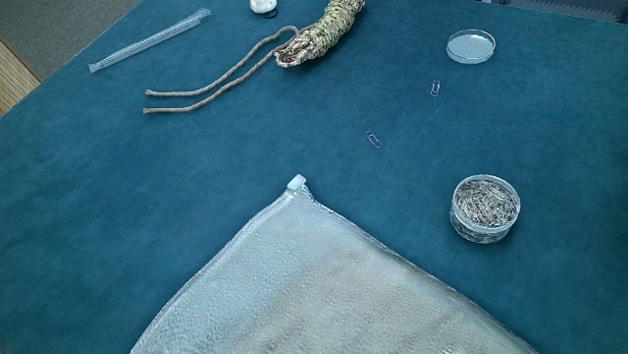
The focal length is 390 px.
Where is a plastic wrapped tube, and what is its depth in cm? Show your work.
Location: (128, 52)
Edges: (90, 71), (209, 11)
Apparent size = sqrt((209 - 90)^2 + (71 - 11)^2) = 133 px
Physical size: about 22.1 cm
Distance from the camera = focal length * physical size / apparent size = 390 * 22.1 / 133 = 64.8 cm
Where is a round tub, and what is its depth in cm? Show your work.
Location: (475, 229)
Edges: (471, 239), (496, 177)
Apparent size = sqrt((496 - 471)^2 + (239 - 177)^2) = 67 px
Physical size: about 6.5 cm
Distance from the camera = focal length * physical size / apparent size = 390 * 6.5 / 67 = 37.8 cm
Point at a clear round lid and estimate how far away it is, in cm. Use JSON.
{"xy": [479, 52], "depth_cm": 51.5}
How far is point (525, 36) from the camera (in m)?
0.52
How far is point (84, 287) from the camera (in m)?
0.42
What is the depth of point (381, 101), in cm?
49.8
